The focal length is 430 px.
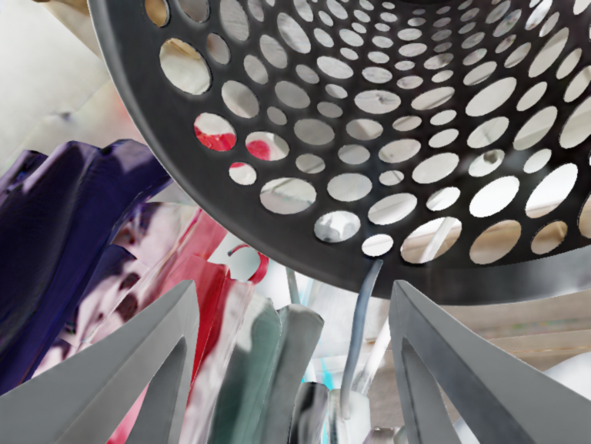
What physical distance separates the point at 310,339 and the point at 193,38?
17.68 inches

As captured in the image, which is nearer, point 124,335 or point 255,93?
point 124,335

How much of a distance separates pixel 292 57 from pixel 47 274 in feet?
1.197

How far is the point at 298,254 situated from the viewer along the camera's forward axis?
0.400m

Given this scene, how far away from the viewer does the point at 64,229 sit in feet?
1.666

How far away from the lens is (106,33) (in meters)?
0.262

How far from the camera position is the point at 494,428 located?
0.198 feet

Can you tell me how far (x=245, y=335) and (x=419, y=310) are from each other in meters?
0.527

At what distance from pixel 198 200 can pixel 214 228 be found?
0.779ft

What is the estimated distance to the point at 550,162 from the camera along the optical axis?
0.409 metres

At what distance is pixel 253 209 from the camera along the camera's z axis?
392 millimetres

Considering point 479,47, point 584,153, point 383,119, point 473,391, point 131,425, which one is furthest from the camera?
point 479,47

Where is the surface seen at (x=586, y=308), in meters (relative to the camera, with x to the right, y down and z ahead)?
(0.507, 0.151, 0.752)

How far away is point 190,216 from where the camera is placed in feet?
1.908

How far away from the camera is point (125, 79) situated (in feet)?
0.940

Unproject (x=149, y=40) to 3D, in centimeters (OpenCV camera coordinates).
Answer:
(-10.0, -12.5, 29.7)

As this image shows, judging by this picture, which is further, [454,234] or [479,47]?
[454,234]

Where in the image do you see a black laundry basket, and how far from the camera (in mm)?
(205, 170), 361 mm
